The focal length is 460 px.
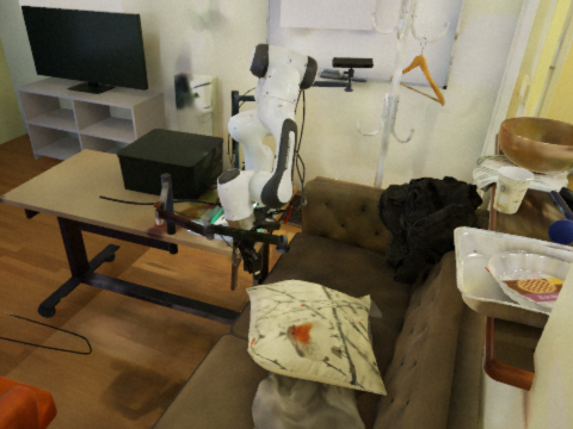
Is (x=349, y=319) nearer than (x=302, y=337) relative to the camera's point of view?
No

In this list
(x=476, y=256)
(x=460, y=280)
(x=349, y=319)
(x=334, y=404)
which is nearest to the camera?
(x=460, y=280)

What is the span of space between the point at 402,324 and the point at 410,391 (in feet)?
1.67

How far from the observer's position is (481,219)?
2043mm

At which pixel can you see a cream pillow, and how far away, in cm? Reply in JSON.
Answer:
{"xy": [308, 335], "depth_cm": 147.0}

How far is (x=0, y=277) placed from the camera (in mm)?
2606

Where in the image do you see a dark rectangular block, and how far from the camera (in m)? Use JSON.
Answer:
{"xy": [562, 231], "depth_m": 1.164}

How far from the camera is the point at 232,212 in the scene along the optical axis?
1.32 m

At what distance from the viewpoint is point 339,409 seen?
54.90 inches

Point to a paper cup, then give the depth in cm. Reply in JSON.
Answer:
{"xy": [507, 201], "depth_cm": 130.5}

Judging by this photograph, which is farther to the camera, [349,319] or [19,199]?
[19,199]

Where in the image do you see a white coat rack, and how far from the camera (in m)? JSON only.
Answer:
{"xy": [393, 101], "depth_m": 2.124}

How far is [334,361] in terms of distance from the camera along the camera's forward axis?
4.666ft

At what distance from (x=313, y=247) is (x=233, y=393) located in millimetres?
903

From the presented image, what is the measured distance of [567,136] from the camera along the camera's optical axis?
1610 mm

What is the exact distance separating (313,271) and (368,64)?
3.007 ft

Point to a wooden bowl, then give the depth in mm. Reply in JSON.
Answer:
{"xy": [531, 151], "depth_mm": 1455}

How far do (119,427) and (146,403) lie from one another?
0.14 m

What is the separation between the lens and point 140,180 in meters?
2.01

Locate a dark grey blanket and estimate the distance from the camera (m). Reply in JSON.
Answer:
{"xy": [420, 222], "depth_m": 1.898}

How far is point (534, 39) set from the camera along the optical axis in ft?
6.05

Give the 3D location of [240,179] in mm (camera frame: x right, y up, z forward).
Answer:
(-131, 100, 1297)

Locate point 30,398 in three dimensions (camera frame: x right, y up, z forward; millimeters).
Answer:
(-706, -509, 1222)
